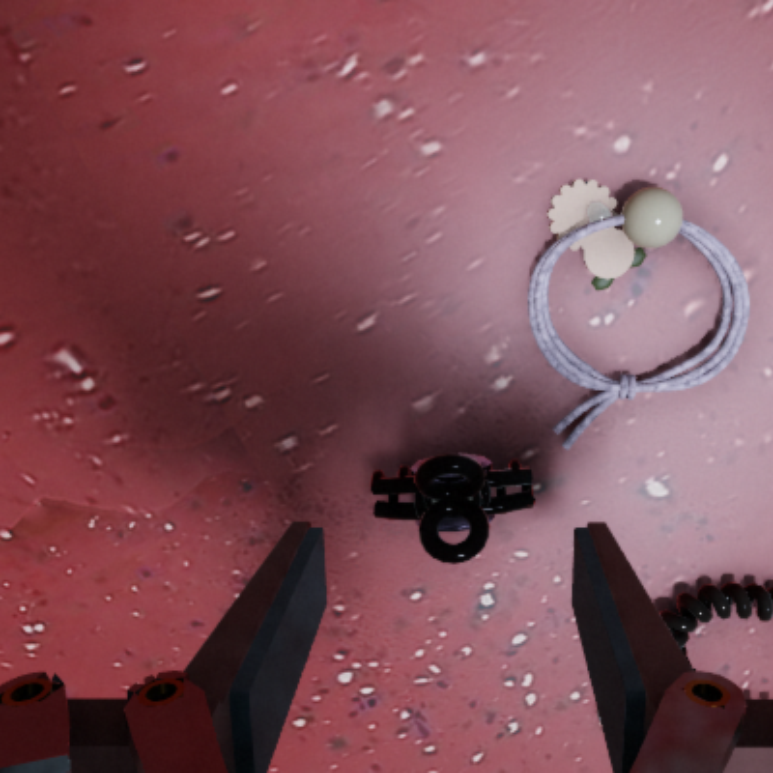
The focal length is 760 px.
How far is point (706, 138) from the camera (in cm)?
18.5
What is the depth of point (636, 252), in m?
0.19
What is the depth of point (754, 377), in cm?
20.0
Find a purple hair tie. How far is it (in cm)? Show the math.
Position in the image: (652, 221)
Edge pixels: (566, 185), (668, 391)
Apparent size = sqrt((668 - 566)^2 + (391 - 185)^2) = 230 px
Physical size ≈ 5.8 cm
Distance from the camera = focal length * physical size / apparent size = 760 * 5.8 / 230 = 19.2 cm
